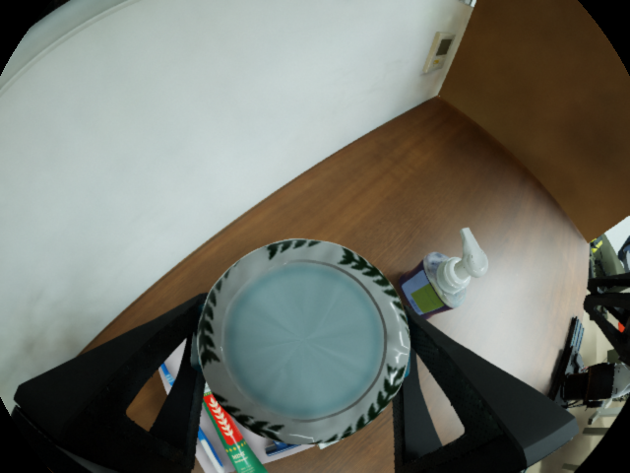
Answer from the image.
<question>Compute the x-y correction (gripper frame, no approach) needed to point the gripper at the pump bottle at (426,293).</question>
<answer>Right by 15.6 centimeters and down by 13.9 centimeters</answer>
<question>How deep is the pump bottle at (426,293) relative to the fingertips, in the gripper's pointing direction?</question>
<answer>16.2 centimeters</answer>
